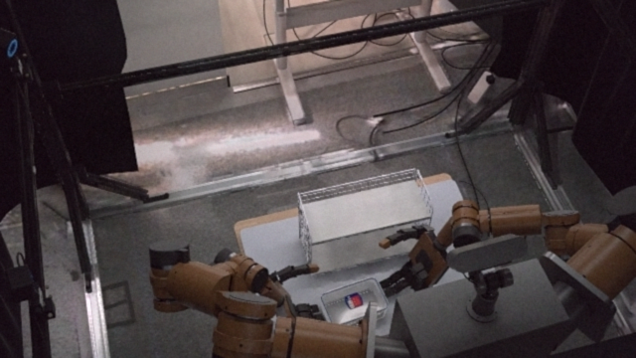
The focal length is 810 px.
(1) Distance from the white wire basket at (344, 220) to point (56, 70)?
A) 3.7 m
B) 1.3 m
C) 2.2 m
Solution: B) 1.3 m
(2) Please report how much more distance separates the camera from the white wire basket at (344, 220) than from point (258, 314).
A) 1.3 m
B) 0.8 m
C) 3.6 m
D) 2.2 m
Solution: B) 0.8 m
(3) Looking at this photo, what's the depth of point (151, 74)?
A) 2.9 m
B) 1.8 m
C) 1.1 m
D) 0.7 m
Solution: A) 2.9 m
(4) Point (327, 15) closer than point (56, 70)?
A) Yes
B) No
Solution: B) No
(5) Quick one: depth of point (261, 229)?
A) 2.8 m
B) 5.1 m
Solution: A) 2.8 m
